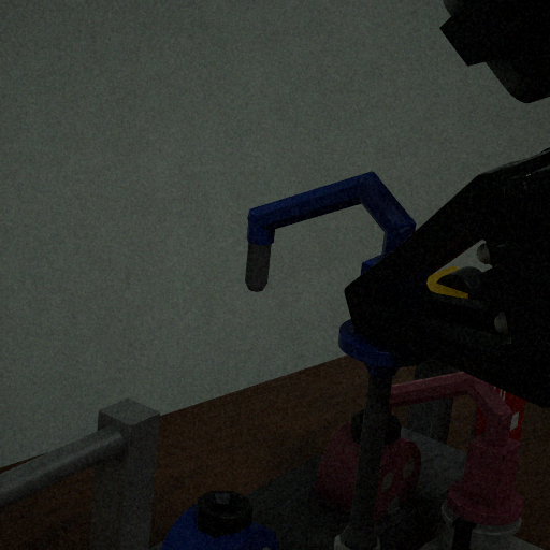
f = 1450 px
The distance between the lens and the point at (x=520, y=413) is 720 mm.
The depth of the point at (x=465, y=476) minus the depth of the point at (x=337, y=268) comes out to -383 mm.
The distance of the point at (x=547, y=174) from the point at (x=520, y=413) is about 364 mm.
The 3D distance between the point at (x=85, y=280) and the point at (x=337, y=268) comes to 219 mm.
